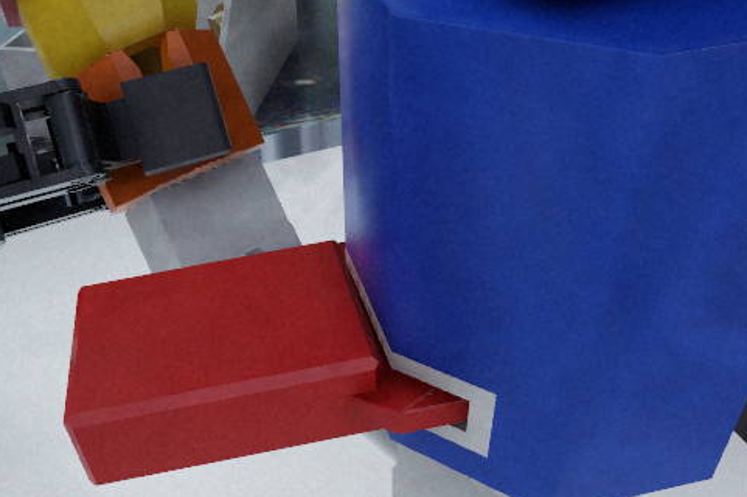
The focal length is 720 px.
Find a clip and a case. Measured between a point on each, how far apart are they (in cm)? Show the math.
Clip: at (243, 331), depth ≈ 7.9 cm
Case: at (264, 31), depth ≈ 35.6 cm
Difference in the image plane ≈ 10.1 cm
Depth difference = 35.6 - 7.9 = 27.7 cm
Straight-line distance = √(difference in the image plane² + depth difference²) = √(10.1² + 27.7²) = 29.5 cm
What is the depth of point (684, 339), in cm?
6.1
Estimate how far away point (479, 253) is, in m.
0.061
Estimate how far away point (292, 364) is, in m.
0.075
